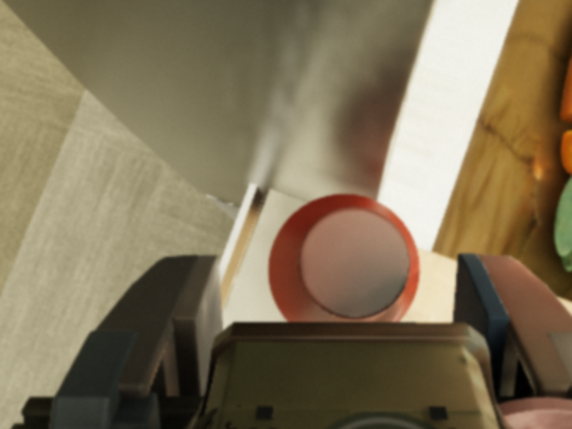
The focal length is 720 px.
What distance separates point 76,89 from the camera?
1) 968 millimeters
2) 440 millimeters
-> 1
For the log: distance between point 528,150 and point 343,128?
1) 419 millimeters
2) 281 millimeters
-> 1
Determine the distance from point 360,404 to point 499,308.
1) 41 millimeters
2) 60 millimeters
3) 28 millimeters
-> 2
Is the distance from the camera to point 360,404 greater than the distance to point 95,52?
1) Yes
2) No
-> 2
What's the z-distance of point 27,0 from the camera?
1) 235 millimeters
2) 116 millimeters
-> 2
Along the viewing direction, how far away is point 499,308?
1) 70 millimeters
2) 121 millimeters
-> 2
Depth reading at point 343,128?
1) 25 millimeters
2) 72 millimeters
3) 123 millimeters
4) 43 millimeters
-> 3
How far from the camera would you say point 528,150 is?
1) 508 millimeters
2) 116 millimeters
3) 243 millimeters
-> 1
